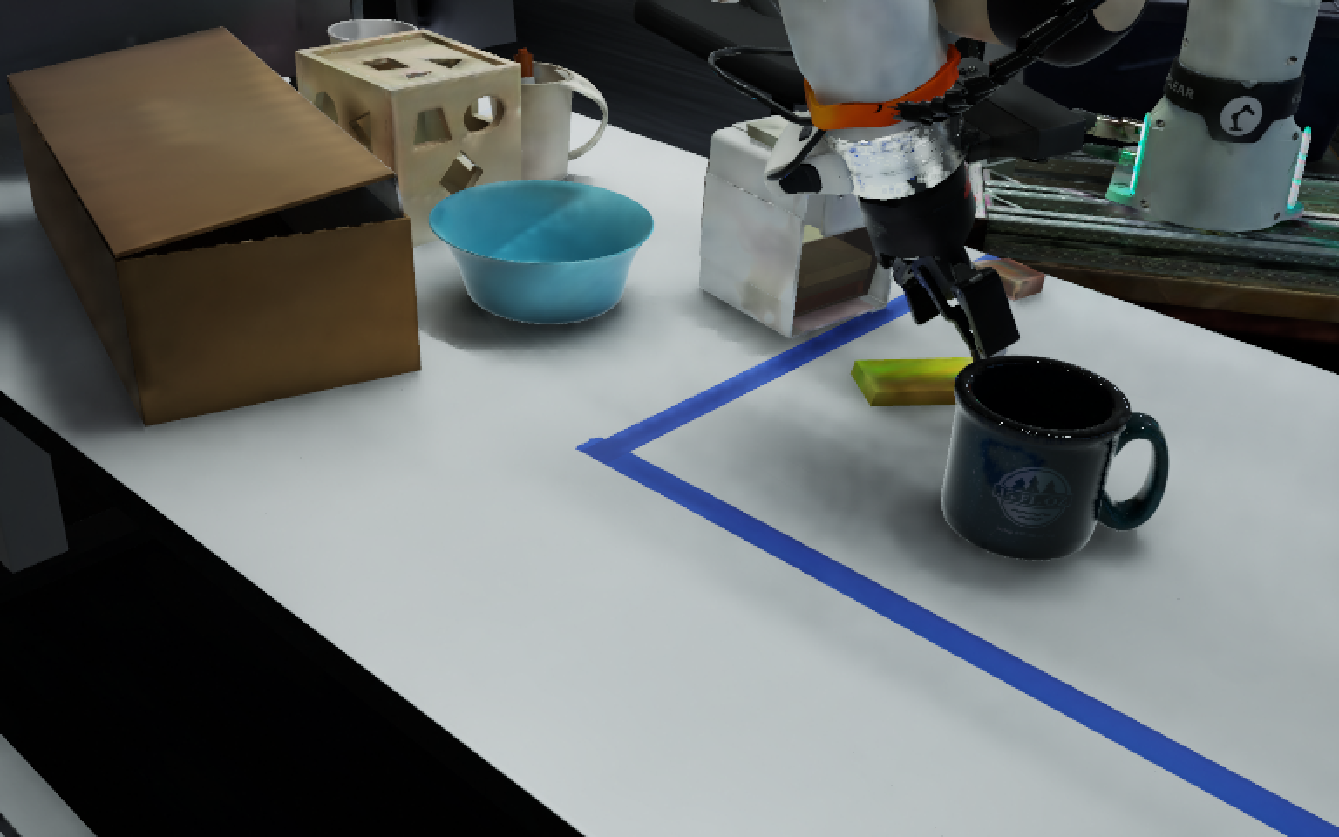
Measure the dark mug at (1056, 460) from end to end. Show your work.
Physical size ≈ 13.2 cm
Endpoints: (948, 448), (1167, 474)
Apparent size = √((1167 − 948)² + (474 − 448)²) = 221 px
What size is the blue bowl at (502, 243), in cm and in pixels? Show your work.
Physical size ≈ 14.4 cm
Endpoints: (449, 251), (636, 251)
Apparent size = 636 − 449 = 187 px
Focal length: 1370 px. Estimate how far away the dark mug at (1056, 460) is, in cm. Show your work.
Distance = focal length × physical size ÷ apparent size = 1370 × 13.2 ÷ 221 = 81.8 cm
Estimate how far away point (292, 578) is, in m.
0.784
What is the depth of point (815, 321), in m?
1.106
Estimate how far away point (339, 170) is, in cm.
94.2
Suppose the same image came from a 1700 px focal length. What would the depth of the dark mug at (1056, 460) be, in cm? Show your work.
Distance = focal length × physical size ÷ apparent size = 1700 × 13.2 ÷ 221 = 101.5 cm
